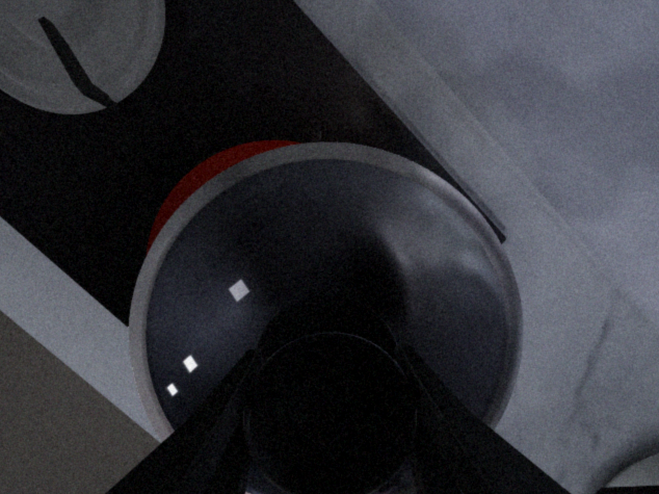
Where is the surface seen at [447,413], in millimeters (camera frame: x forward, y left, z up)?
(62, -30, -42)

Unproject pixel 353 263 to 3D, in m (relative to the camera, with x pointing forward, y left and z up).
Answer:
(0.106, -0.011, -0.007)

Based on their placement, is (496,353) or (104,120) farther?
(104,120)

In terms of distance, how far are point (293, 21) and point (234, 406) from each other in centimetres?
37.1

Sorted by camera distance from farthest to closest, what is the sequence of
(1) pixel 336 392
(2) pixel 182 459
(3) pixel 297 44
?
(3) pixel 297 44 → (1) pixel 336 392 → (2) pixel 182 459

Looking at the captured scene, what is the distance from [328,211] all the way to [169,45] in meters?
0.332

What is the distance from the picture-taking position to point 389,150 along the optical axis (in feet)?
0.969

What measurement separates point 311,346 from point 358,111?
0.960 ft

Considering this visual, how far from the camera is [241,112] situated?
288 mm

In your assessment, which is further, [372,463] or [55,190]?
[55,190]

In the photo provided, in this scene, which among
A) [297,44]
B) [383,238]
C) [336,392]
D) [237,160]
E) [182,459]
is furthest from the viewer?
[297,44]

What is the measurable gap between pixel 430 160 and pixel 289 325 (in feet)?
0.916

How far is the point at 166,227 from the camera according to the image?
0.112m

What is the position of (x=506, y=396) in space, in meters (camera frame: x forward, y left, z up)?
(0.122, -0.090, -0.076)

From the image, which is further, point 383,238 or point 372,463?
point 383,238

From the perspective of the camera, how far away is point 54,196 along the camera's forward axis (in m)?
0.295

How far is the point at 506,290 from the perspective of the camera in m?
0.118

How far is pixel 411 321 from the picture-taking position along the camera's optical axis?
10.8 centimetres

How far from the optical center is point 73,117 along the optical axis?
286mm

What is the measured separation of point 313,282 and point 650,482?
551 mm

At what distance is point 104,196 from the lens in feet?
0.971

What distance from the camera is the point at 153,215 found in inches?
11.78

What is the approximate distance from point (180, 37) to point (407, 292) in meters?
0.374
